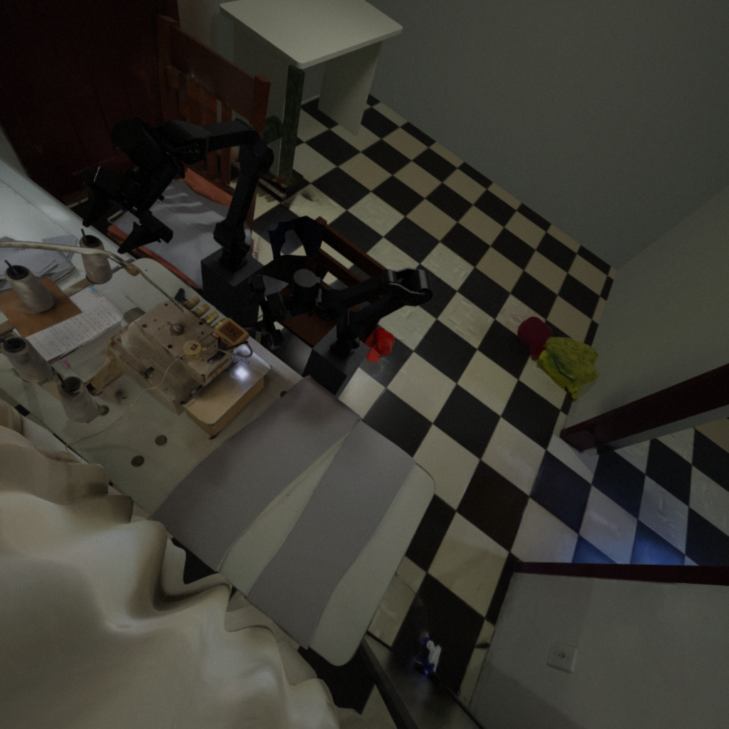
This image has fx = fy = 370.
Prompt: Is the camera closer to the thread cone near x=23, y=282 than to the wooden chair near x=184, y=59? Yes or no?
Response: yes

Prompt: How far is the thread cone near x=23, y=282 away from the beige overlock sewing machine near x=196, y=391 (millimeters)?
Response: 376 mm

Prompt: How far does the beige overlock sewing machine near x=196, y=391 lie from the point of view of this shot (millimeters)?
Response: 849 mm

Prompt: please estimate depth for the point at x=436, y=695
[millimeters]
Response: 1206 mm

